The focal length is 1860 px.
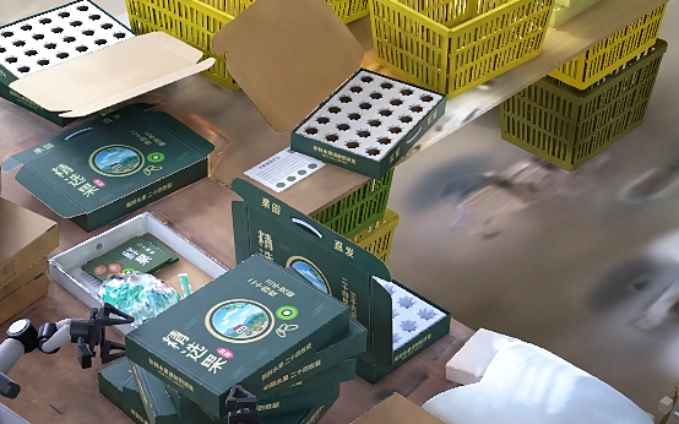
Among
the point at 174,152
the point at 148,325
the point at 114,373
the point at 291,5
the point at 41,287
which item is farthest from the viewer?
the point at 291,5

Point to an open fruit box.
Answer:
[101, 56]

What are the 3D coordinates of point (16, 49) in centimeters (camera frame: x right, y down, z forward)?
(-100.0, -50.3, 575.9)

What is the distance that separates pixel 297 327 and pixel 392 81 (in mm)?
1689

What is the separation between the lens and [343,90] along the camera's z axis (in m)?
5.764

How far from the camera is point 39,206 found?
5310 mm

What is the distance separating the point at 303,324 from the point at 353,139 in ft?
4.373

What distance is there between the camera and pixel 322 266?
463.2cm

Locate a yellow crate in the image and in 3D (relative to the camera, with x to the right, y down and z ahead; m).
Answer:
(444, 70), at (0.324, -0.438, 5.770)

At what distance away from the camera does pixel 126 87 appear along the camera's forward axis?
5.523 m

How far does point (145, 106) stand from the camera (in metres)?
5.630

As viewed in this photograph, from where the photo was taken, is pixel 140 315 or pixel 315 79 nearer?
pixel 140 315

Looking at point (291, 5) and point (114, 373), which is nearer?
point (114, 373)

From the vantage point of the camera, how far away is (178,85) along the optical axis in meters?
5.869

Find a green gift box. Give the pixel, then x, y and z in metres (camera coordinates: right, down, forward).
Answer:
(229, 322), at (-0.254, 0.256, 4.295)

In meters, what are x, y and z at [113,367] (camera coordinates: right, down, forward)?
(-0.567, 0.388, 4.652)

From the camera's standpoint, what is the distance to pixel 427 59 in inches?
229.00

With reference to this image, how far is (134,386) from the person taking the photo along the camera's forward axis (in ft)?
14.751

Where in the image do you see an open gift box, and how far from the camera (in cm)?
(276,37), 568.0 cm

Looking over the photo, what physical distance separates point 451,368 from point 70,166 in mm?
1334

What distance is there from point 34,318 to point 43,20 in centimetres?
134.5
